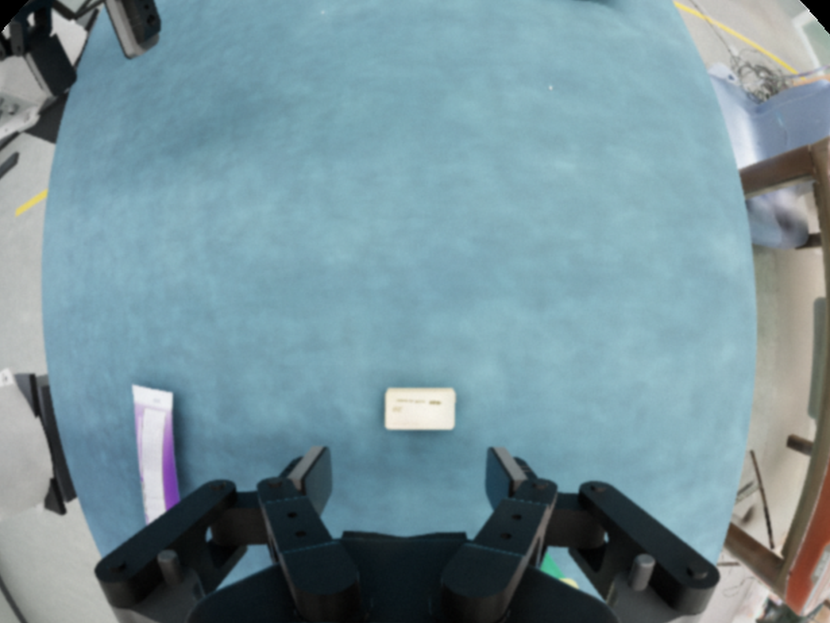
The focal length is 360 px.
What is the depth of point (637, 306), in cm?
22.9
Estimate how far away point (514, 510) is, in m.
0.082
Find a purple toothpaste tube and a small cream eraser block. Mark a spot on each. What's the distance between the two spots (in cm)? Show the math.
Purple toothpaste tube: pixel (159, 434), depth ≈ 22.6 cm
Small cream eraser block: pixel (431, 411), depth ≈ 22.6 cm
Gap in the image plane ≈ 20.4 cm
Depth gap = 22.6 - 22.6 = 0.0 cm
Straight-line distance = √(gap in the image plane² + depth gap²) = √(20.4² + 0.0²) = 20.4 cm
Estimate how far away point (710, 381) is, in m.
0.234
